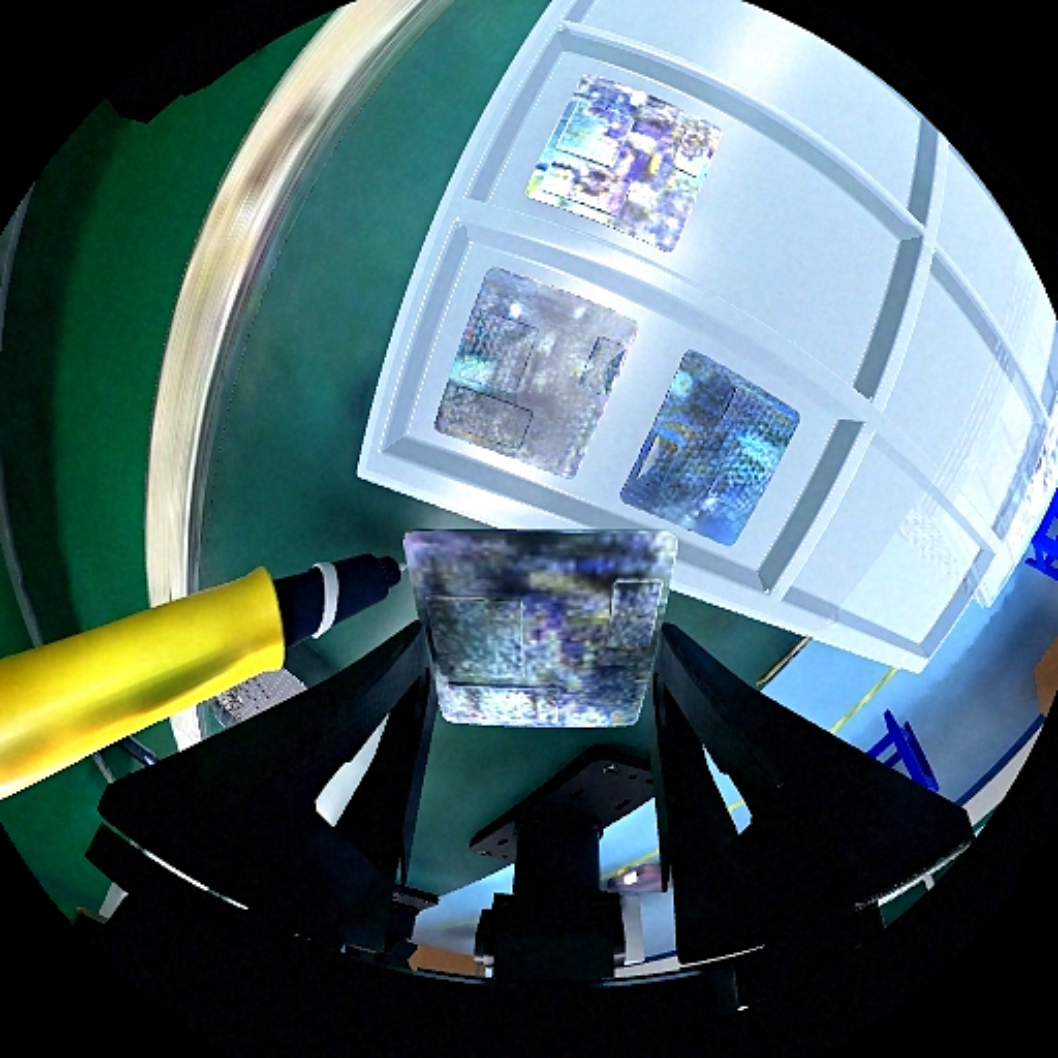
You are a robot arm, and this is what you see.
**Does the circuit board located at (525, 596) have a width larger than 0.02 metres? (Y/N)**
Y

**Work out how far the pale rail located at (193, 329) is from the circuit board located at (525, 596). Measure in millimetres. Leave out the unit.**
199

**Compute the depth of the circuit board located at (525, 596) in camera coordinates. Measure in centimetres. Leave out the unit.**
9.1

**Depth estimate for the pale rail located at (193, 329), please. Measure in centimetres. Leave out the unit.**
13.7

